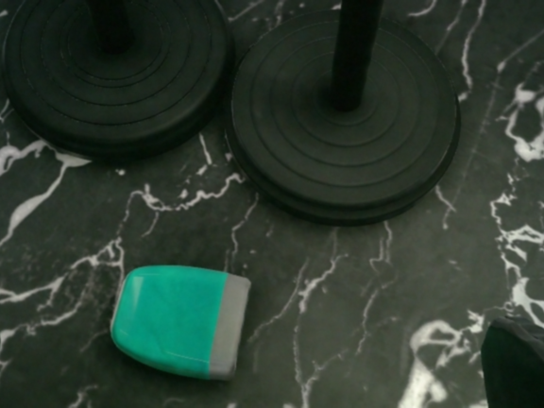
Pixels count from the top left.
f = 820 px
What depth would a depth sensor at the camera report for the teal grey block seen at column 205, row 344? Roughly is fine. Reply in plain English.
The range from the camera to the teal grey block seen at column 205, row 344 is 34 centimeters.

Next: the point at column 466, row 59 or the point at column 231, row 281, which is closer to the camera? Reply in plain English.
Comparing how far the point at column 466, row 59 and the point at column 231, row 281 are from the camera, the nearer is the point at column 231, row 281.

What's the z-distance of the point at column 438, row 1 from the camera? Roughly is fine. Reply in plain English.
Looking through the camera, the point at column 438, row 1 is about 43 centimeters away.

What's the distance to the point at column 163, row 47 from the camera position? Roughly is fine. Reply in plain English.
The scene depth at the point at column 163, row 47 is 39 centimeters.

